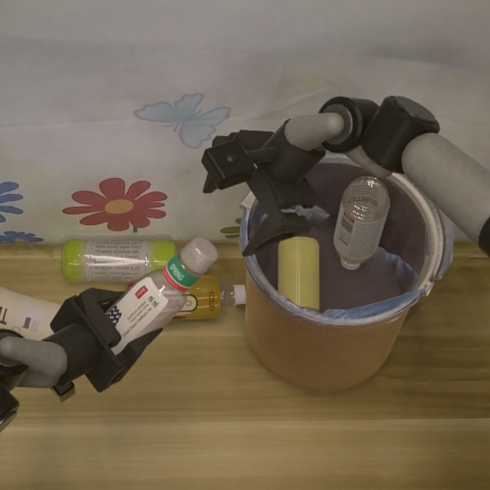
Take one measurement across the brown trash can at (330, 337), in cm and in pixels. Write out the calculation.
Physical size ≈ 21.1 cm
Endpoints: (245, 325), (391, 347)
Size in pixels = √((391 - 245)² + (347 - 325)²) = 148 px
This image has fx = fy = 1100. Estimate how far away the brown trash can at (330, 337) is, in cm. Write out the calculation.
Distance from the camera = focal length × physical size / size in pixels = 1100 × 21.1 / 148 = 156.8 cm
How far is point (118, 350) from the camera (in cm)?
129.8
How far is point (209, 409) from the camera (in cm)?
157.2
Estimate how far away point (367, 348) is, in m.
1.459
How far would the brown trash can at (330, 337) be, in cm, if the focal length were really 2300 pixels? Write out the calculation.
Distance from the camera = focal length × physical size / size in pixels = 2300 × 21.1 / 148 = 327.9 cm
